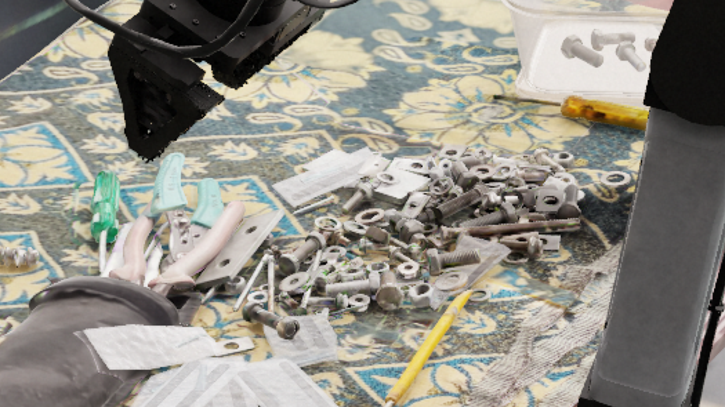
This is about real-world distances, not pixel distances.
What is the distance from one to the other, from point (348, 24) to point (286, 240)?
0.412 m

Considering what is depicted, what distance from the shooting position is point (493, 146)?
2164 millimetres

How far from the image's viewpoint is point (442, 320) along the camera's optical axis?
1.901 m

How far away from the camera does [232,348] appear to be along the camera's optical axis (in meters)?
1.905

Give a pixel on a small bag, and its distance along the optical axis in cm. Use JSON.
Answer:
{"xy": [286, 400], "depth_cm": 182.5}

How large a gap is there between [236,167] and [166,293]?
236 mm

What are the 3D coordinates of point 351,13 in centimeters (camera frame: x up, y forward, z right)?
(17.5, 242.8, -1.0)

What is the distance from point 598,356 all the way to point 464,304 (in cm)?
42.4

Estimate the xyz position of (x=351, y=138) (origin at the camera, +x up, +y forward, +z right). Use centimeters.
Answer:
(5.4, 219.6, -0.9)

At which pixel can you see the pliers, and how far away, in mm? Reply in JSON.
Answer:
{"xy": [232, 213], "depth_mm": 2056}

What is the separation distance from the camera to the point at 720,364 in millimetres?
3317

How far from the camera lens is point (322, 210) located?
2.085 m

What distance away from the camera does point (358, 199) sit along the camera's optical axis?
2.081 m

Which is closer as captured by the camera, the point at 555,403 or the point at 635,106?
the point at 555,403

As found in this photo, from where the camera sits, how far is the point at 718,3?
53.69 inches

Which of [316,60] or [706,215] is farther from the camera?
[316,60]

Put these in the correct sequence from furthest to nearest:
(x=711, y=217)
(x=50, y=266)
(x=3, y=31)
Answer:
(x=3, y=31), (x=50, y=266), (x=711, y=217)

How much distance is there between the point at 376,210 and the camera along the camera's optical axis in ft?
6.786

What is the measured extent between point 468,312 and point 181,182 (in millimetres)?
327
